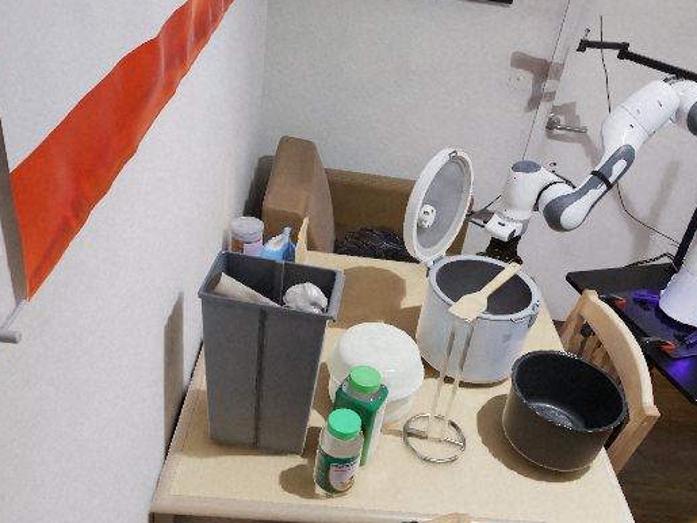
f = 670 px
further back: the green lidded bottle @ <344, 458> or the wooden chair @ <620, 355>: wooden chair
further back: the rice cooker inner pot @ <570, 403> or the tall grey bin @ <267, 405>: rice cooker inner pot
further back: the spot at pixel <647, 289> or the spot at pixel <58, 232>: spot at pixel <647, 289>
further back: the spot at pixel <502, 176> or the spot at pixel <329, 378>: spot at pixel <502, 176>
